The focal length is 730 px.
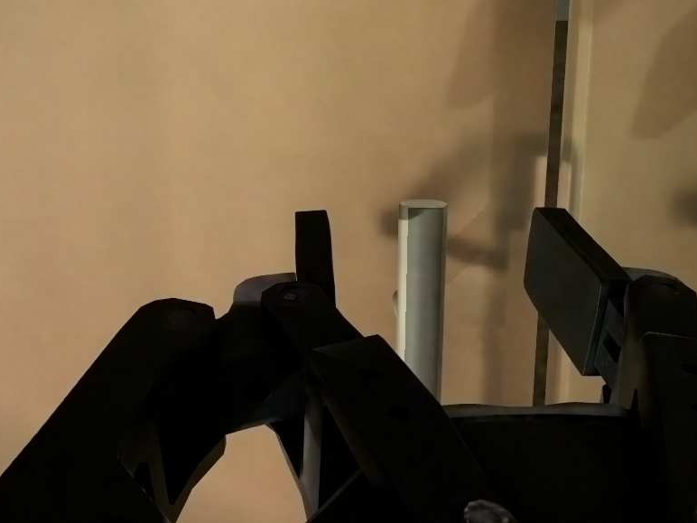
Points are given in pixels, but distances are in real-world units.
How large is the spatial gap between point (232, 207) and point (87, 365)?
0.064m

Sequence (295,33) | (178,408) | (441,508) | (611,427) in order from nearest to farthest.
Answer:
(441,508)
(611,427)
(178,408)
(295,33)

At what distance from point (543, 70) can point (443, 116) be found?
0.096 ft

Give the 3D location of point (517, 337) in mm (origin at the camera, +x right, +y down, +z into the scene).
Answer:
(49, 22, 216)

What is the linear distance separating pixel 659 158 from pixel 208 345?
0.455 ft

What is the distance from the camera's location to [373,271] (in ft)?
0.683

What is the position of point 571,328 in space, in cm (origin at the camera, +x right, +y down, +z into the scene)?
(4.5, 1.3, 14.9)

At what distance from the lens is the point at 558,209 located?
166 mm

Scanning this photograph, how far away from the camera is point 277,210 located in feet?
0.663

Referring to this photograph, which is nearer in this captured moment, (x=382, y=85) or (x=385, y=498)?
(x=385, y=498)

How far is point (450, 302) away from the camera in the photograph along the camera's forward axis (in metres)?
0.212

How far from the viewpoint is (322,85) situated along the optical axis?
0.194 meters

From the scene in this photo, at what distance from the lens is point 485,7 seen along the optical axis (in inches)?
7.54

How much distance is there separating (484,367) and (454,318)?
0.058ft

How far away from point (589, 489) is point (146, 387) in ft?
0.192

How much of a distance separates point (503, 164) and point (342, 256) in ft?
0.169

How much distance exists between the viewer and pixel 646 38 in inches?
7.42

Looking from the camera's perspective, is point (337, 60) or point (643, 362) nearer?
point (643, 362)

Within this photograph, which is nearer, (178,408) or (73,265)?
(178,408)

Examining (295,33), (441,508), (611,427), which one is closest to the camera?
(441,508)

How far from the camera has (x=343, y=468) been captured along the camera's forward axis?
108mm

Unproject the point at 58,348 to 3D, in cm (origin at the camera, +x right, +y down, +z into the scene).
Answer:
(-8.4, 2.5, 20.9)

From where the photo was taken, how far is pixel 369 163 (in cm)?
20.0
